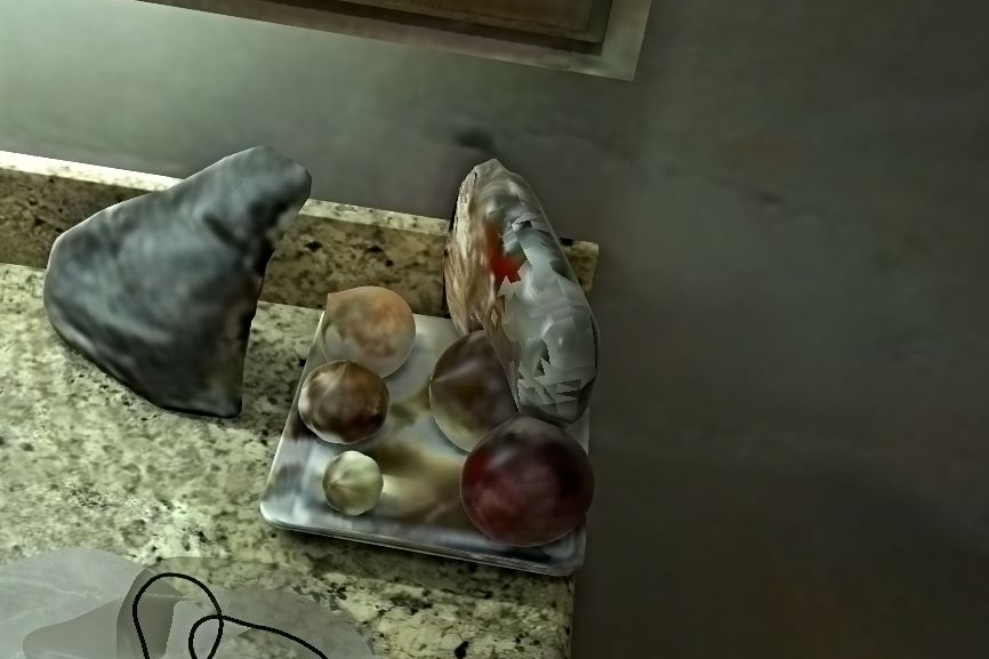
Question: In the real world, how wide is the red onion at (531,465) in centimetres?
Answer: 10 centimetres

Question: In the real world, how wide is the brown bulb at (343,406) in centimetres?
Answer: 7 centimetres

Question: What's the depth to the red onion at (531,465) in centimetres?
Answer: 134 centimetres

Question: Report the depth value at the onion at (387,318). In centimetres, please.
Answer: 146 centimetres

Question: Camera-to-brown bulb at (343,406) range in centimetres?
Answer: 141 centimetres

